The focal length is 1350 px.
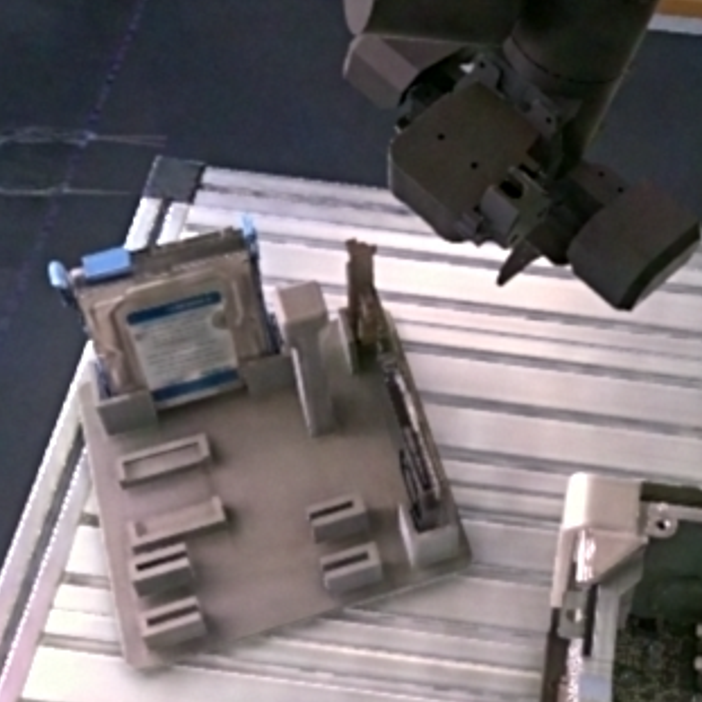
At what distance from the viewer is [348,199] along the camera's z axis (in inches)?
41.23

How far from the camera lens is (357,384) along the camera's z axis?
3.110 ft

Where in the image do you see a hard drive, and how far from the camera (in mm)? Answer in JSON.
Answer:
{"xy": [141, 330], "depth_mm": 862}

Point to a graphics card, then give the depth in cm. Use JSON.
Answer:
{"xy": [371, 330], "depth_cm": 91.9}

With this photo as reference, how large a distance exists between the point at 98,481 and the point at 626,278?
45.2cm

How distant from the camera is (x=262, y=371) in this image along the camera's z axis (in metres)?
0.92

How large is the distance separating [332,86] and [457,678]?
1.54 meters

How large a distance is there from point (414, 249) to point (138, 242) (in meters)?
0.21

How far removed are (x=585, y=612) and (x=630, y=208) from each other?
0.22 m

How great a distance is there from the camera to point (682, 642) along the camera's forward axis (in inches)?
31.97

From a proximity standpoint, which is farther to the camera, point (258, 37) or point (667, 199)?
point (258, 37)

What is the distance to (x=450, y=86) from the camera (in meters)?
0.64

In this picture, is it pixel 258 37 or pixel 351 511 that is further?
pixel 258 37

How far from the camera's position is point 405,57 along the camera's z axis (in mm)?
630

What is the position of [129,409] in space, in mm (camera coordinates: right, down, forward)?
(-143, 37, 918)

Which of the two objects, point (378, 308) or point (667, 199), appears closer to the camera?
point (667, 199)

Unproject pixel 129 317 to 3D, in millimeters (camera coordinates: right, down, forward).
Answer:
(-133, -22, 847)

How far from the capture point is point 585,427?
92.7 centimetres

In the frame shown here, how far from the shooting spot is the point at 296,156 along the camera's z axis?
7.091ft
